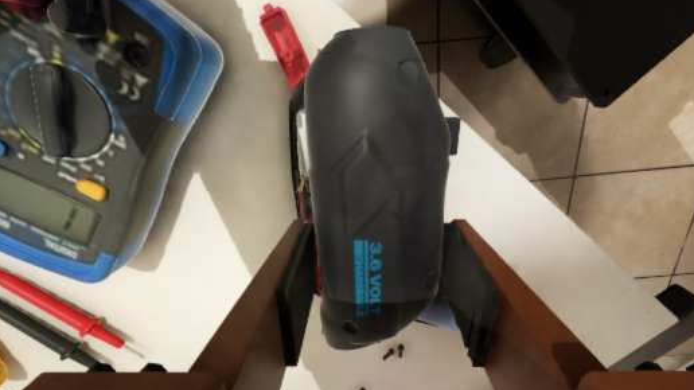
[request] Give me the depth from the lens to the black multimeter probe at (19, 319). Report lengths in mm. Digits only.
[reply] 202
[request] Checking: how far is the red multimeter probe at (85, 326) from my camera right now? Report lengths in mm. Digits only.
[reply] 198
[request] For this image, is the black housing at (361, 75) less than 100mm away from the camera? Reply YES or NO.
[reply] YES.
